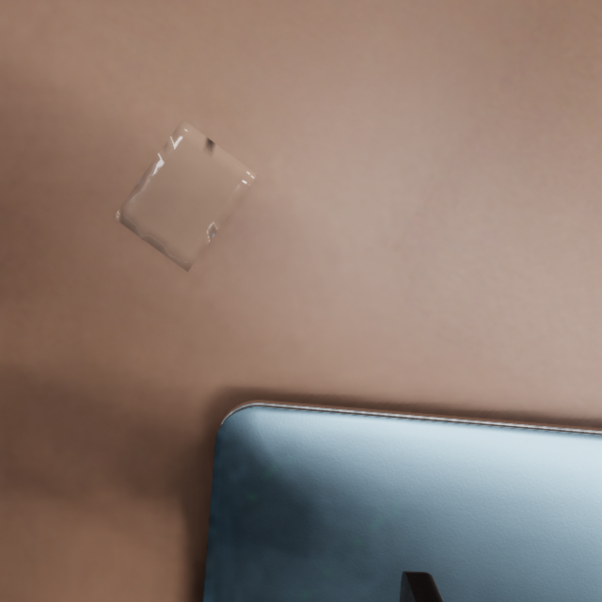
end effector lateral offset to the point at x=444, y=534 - Right: 6.2 cm.
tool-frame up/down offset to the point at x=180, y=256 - Up: 7.4 cm.
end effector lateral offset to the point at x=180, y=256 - Left: 1.1 cm.
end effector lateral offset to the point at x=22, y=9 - Left: 5.4 cm.
